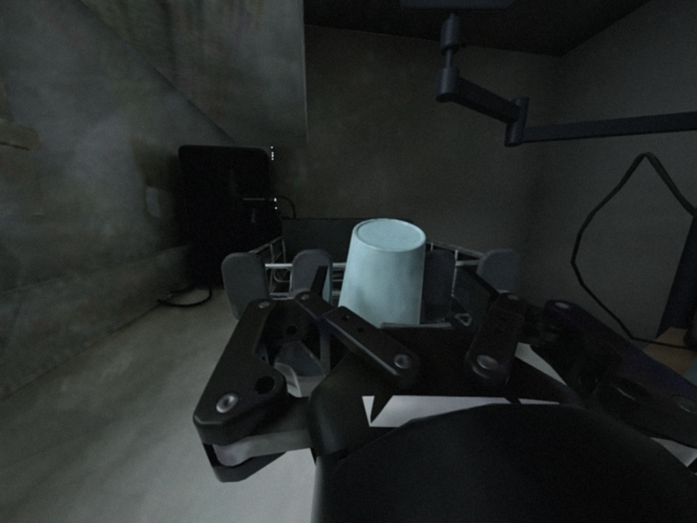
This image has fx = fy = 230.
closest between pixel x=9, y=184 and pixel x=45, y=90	Pixel x=9, y=184.
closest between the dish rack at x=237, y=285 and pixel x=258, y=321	Pixel x=258, y=321.
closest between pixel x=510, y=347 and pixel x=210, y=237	Pixel x=510, y=347.
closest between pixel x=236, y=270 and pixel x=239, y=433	Pixel x=239, y=433.
